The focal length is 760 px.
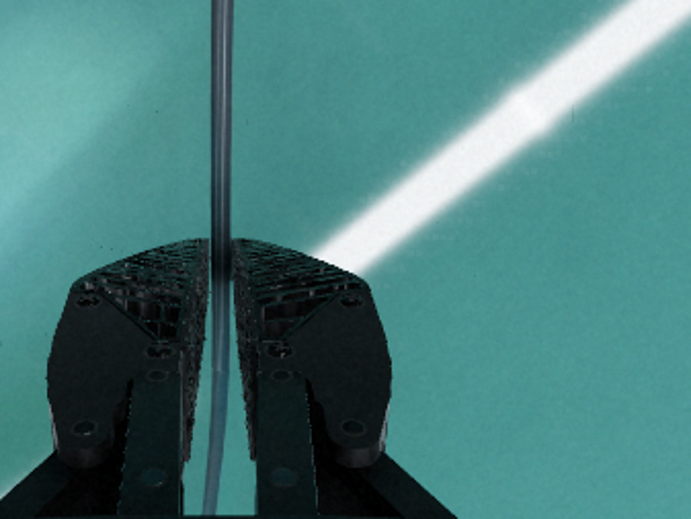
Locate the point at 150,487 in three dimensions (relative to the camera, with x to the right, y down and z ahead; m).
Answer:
(-0.027, 0.031, 0.103)

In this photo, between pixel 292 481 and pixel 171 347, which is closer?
pixel 292 481

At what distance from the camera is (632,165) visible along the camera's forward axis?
12.69 inches

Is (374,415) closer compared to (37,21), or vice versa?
(374,415)

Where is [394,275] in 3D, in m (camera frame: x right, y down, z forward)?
(0.020, 0.007, 0.331)

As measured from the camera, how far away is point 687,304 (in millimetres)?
356

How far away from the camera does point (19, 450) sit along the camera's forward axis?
13.63 inches

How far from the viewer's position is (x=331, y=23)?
10.96 inches

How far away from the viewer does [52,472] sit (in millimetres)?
109

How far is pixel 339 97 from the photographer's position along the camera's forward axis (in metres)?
0.292

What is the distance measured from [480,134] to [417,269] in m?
0.063

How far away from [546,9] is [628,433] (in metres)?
0.206

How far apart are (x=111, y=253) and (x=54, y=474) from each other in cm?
20.9

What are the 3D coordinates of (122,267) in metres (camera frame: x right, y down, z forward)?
(-0.051, 0.002, 0.167)

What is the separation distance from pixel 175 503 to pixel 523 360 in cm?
27.7

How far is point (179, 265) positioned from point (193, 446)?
0.210m

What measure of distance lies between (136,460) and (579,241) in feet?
0.861

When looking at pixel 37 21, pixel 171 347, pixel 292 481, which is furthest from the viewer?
pixel 37 21

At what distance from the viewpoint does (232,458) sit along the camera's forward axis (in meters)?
0.364

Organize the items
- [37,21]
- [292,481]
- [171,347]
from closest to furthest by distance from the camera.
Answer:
[292,481] < [171,347] < [37,21]

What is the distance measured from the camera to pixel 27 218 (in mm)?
295

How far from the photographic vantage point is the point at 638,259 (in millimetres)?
343
